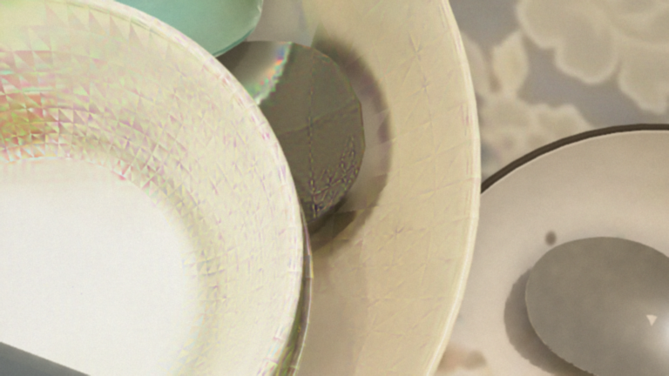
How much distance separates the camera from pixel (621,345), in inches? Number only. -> 10.4
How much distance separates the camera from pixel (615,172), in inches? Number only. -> 10.5
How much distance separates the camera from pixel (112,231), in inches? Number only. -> 7.9
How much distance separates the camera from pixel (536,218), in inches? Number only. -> 10.3
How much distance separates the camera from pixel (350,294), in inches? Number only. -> 9.1
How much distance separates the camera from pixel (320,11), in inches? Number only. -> 9.8
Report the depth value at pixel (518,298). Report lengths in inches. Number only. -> 10.3
